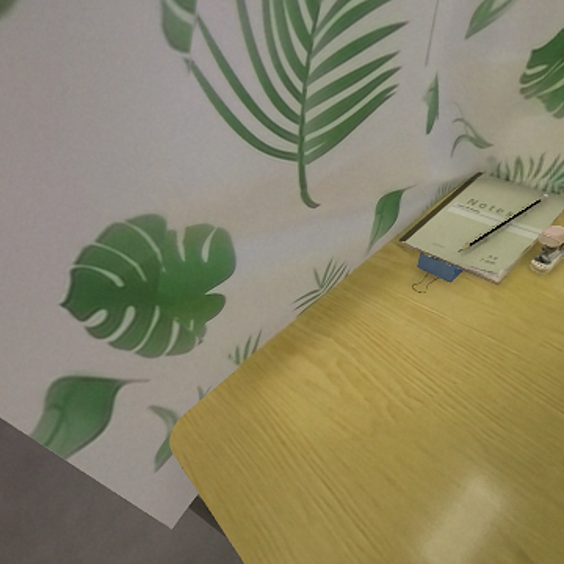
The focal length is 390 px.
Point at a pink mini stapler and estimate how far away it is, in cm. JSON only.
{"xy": [555, 245], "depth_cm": 45.3}
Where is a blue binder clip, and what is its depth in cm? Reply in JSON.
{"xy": [437, 267], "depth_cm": 49.5}
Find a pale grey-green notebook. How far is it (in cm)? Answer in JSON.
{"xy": [461, 206], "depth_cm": 59.7}
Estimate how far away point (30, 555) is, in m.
1.03
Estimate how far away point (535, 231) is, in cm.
52.7
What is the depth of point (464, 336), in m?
0.43
